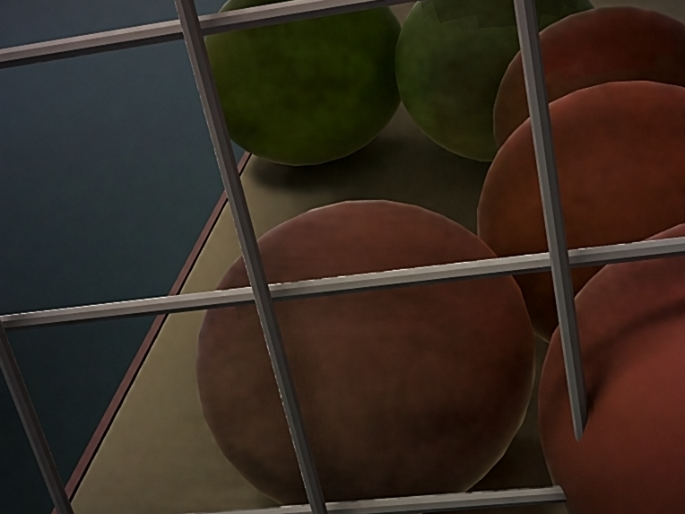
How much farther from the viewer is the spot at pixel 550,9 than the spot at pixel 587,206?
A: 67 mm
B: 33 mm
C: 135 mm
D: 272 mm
C
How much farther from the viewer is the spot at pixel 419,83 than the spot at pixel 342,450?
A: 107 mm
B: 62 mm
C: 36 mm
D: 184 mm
D
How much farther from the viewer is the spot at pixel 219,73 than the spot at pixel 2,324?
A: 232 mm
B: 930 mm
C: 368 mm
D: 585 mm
A
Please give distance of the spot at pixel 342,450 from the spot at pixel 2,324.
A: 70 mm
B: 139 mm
A
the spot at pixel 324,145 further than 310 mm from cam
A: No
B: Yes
B
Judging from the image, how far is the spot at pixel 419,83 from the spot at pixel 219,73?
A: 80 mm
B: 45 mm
A
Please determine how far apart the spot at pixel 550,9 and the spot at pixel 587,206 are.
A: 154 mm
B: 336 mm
A
